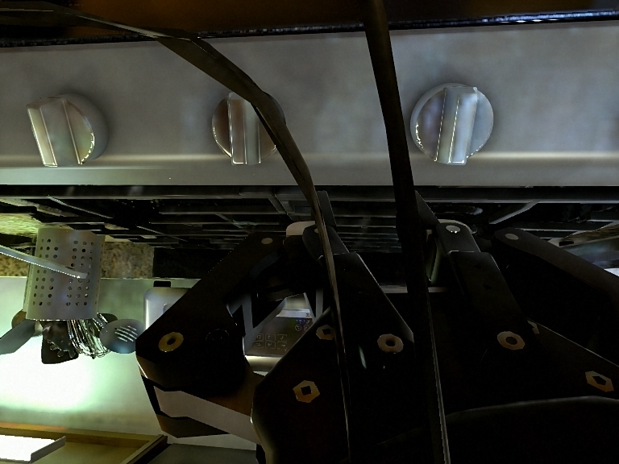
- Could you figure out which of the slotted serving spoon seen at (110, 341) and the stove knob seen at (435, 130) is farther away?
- The slotted serving spoon.
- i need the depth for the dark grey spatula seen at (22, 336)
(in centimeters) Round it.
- 75 cm.
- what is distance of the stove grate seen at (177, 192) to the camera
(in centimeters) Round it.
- 32 cm.
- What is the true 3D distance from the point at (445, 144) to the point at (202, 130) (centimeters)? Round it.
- 16 cm.
